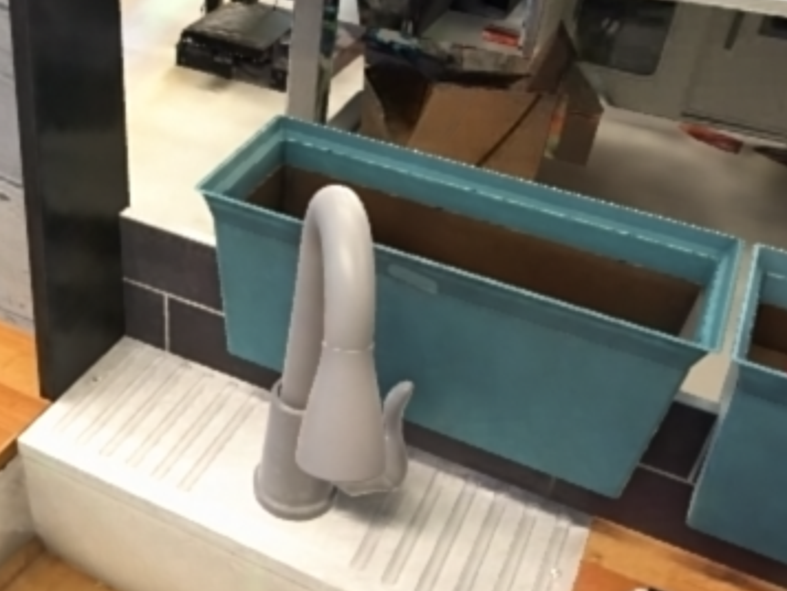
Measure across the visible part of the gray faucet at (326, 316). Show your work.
Physical size ~ 12.0 cm
Opposite edges: (318, 192), (337, 482)
Size in pixels = sqrt((337 - 318)**2 + (482 - 192)**2) = 291 px
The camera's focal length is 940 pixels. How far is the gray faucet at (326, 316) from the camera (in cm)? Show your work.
Distance = focal length * physical size / size in pixels = 940 * 12.0 / 291 = 38.8 cm
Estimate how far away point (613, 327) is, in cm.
41.6
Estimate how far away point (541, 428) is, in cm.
47.9
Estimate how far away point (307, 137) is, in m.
0.55
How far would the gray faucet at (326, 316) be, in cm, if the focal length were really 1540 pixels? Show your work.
Distance = focal length * physical size / size in pixels = 1540 * 12.0 / 291 = 63.5 cm
